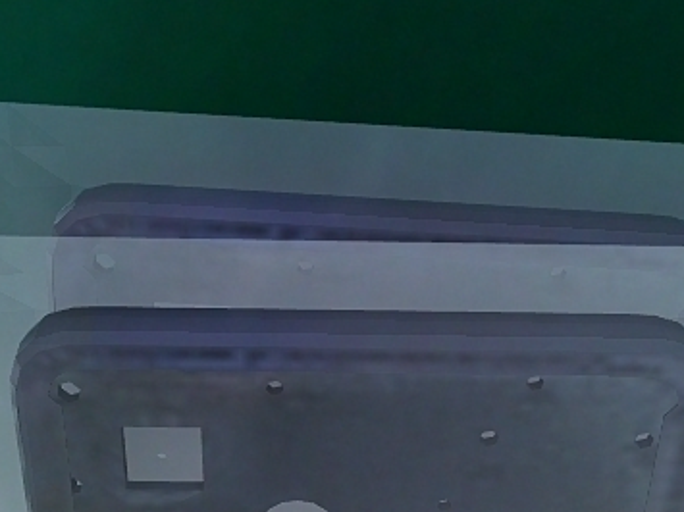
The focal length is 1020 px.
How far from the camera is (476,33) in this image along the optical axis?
0.13 metres

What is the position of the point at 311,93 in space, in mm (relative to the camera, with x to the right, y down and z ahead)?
(-4, -21, 133)

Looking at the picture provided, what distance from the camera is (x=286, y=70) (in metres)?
0.13

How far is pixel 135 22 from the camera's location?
0.13m

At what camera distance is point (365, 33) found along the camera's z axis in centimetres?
13.0

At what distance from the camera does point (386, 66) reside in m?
0.13

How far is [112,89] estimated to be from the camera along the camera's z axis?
0.13 metres

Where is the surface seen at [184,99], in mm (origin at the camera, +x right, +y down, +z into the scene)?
(-21, -20, 133)

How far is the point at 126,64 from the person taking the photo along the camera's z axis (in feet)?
0.43

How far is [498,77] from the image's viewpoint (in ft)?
0.44

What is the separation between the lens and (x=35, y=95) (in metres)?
0.13

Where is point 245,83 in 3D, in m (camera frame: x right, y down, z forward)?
(-0.012, -0.022, 0.132)
